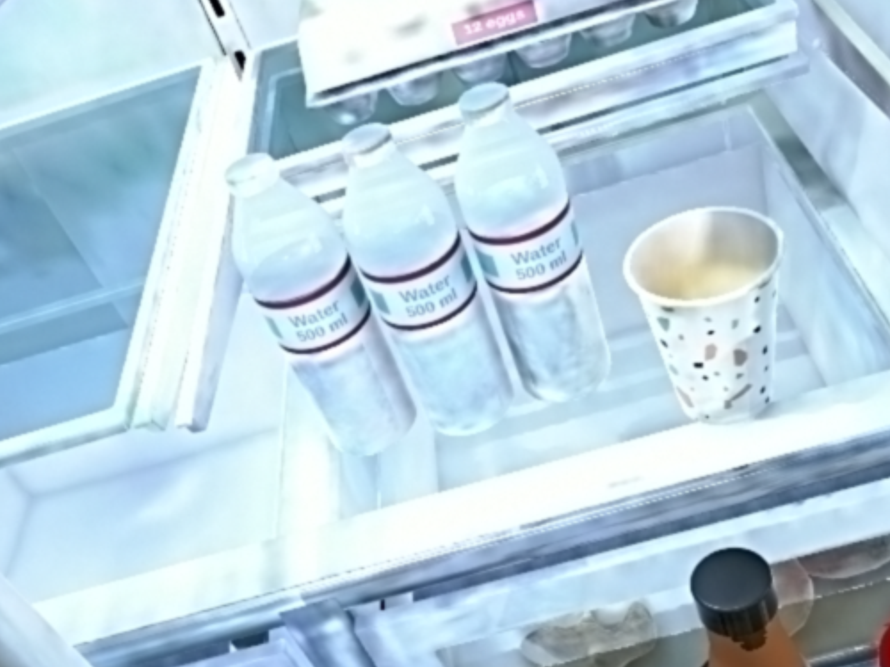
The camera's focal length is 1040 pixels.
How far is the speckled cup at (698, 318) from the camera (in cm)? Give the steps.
Physical span: about 12.4 cm
Opposite edges: (689, 416), (709, 206)
Span in the image = sqrt((709 - 689)^2 + (416 - 206)^2) = 211 px
Distance = focal length * physical span / span in the image = 1040 * 12.4 / 211 = 61.1 cm
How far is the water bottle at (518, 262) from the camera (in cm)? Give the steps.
Physical span: about 6.2 cm
Opposite edges: (482, 274), (581, 243)
Span in the image = sqrt((581 - 482)^2 + (274 - 243)^2) = 104 px
Distance = focal length * physical span / span in the image = 1040 * 6.2 / 104 = 62.0 cm
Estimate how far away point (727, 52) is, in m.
0.630
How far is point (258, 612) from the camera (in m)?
0.628
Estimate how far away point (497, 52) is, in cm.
62.2
